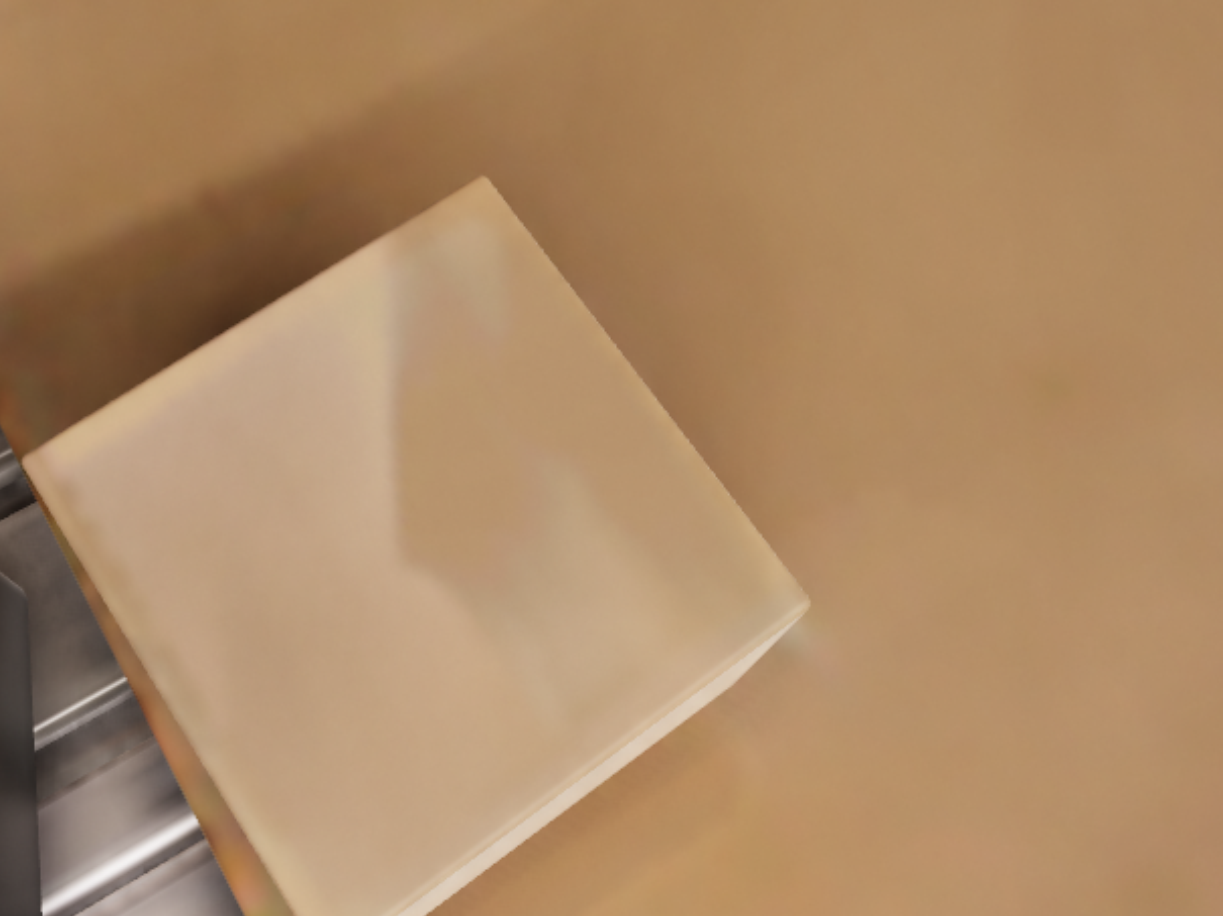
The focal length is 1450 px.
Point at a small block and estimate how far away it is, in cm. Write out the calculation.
Pixel: (403, 500)
Opposite edges: (272, 303), (578, 800)
Size in the image = √((578 − 272)² + (800 − 303)²) = 584 px
Real size ≈ 5.9 cm
Depth = focal length × real size ÷ size in the image = 1450 × 5.9 ÷ 584 = 14.6 cm
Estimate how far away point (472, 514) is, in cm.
14.5
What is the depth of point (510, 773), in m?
0.137
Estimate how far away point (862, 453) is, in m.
0.211
